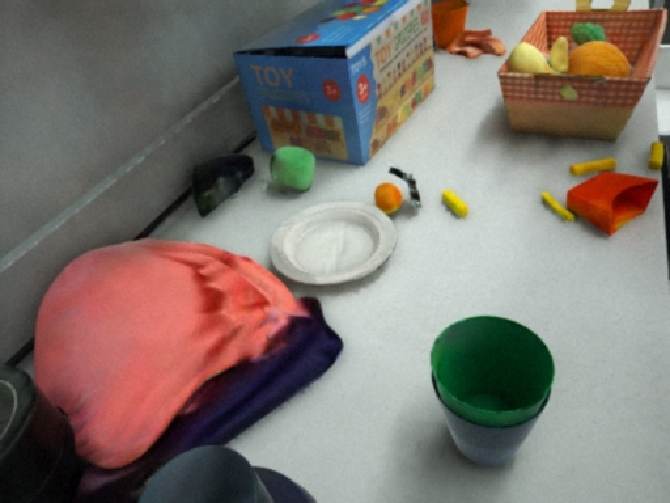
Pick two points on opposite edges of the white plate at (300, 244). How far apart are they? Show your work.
True size ~ 15.2 cm
Edges: (269, 255), (395, 230)
Apparent size = sqrt((395 - 269)**2 + (255 - 230)**2) = 128 px
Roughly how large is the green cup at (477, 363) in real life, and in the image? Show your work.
True size ~ 7.9 cm
Edges: (434, 342), (545, 397)
Apparent size = sqrt((545 - 434)**2 + (397 - 342)**2) = 124 px
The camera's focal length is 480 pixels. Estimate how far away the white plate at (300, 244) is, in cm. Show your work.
Distance from the camera = focal length * true size / apparent size = 480 * 15.2 / 128 = 57.0 cm
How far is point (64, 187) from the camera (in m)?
0.566
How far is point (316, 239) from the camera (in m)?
0.608
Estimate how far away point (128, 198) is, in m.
0.629
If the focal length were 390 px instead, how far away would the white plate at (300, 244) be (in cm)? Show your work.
Distance from the camera = focal length * true size / apparent size = 390 * 15.2 / 128 = 46.3 cm
